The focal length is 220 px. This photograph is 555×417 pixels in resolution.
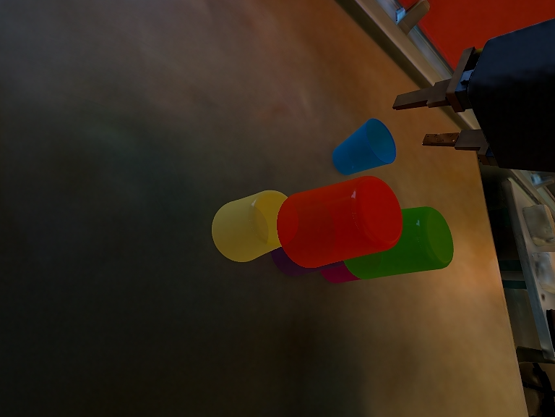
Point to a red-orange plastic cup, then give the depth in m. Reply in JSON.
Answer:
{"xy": [376, 218], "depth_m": 0.156}

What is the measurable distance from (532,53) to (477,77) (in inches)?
1.00

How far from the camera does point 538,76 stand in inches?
5.09

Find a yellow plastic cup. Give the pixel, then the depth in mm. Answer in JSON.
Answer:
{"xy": [254, 226], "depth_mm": 200}

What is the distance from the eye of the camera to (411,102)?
0.21 m

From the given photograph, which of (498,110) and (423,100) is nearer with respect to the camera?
(498,110)

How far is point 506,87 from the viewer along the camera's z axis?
0.14m

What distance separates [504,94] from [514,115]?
2.6 centimetres

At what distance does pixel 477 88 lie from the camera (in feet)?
0.50

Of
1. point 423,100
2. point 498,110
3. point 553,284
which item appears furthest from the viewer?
point 553,284

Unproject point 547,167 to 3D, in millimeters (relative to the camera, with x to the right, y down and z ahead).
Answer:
(242, -37, 199)

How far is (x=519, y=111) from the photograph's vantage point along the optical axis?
0.503 feet

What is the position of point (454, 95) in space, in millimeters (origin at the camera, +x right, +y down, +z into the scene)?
(134, -85, 168)

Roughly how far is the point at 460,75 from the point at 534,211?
4.212 ft

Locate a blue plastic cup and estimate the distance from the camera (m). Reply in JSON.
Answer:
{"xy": [370, 141], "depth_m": 0.403}

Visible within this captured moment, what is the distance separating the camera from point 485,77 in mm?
149

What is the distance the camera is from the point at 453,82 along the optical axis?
0.17m

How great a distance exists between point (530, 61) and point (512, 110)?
3.2 centimetres

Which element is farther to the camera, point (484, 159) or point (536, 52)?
point (484, 159)

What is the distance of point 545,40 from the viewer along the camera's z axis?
13.0cm
